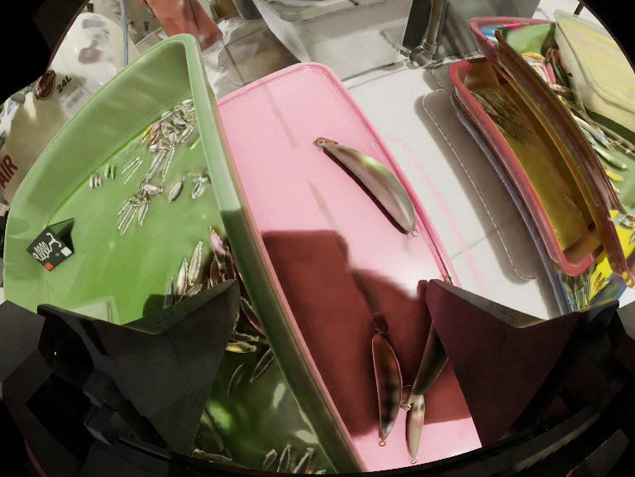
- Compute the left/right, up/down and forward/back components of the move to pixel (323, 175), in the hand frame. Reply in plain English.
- The move is 0.2 in to the left, 1.8 in up and 1.6 in forward.
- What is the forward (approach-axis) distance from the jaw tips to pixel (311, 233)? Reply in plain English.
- 1.0 in in the pointing direction.
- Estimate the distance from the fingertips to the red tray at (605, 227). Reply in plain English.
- 13.0 in.
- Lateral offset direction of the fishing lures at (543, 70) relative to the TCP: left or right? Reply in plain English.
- Easy: right.
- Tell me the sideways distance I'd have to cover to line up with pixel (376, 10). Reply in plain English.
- 2.7 in to the right, roughly.
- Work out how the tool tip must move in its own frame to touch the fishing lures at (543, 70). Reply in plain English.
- Using the gripper's own axes, the move from the fingertips to the fishing lures at (543, 70) is 12.1 in to the right, 8.4 in up and 6.8 in forward.
